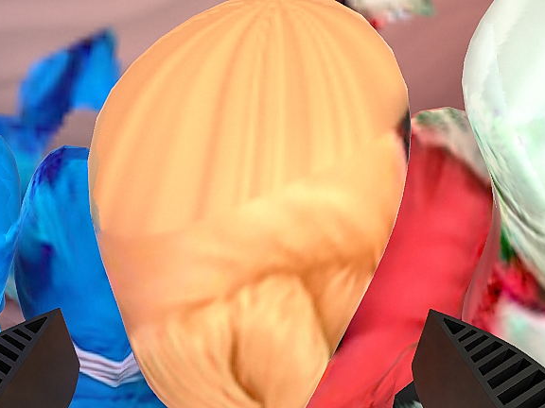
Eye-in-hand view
**Which is nearer to the camera, would you say: the surface at (3, 344) or the surface at (1, 248)?**
The surface at (3, 344).

**Measure how far the surface at (220, 237) and the surface at (3, 344) are from each other. A rough figure will do. Don't use digits.**
Six centimetres.

**What's the camera's distance to the surface at (321, 59)? A rough figure will do. Don't use digits.**
Eight centimetres.

**Camera-to-surface at (355, 15) range? A rough figure will do. Don't use digits.**
Nine centimetres.

**From the camera, how far is the light orange yarn skein at (300, 163)? A rough figure will do. Don't use digits.**
Nine centimetres.

**Tell me how far into the scene the surface at (220, 237) sits, measured from the camera. A rough figure will do. Don't use digits.**
Eight centimetres.

